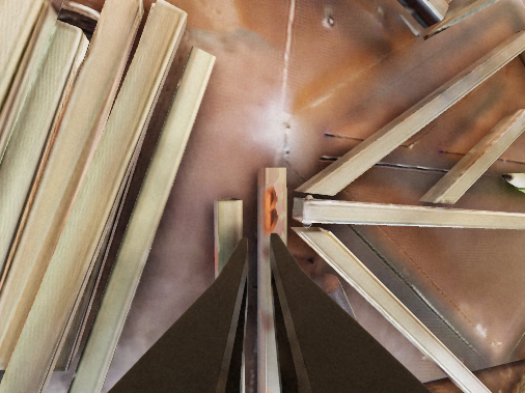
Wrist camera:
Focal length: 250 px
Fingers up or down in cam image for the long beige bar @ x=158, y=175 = Up
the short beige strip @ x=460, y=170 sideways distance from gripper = 14.4 cm to the right
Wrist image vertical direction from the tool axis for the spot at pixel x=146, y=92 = Up
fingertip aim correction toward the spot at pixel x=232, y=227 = 1.2 cm to the left; 0.4 cm up
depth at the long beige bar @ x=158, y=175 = 10.7 cm
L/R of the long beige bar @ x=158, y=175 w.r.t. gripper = Left
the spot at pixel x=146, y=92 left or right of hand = Left
